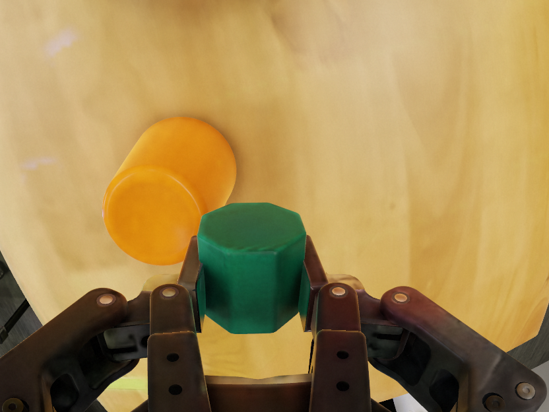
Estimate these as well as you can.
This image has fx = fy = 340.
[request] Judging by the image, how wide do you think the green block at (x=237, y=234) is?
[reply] 3.4 cm
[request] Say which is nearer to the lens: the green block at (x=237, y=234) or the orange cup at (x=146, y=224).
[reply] the green block
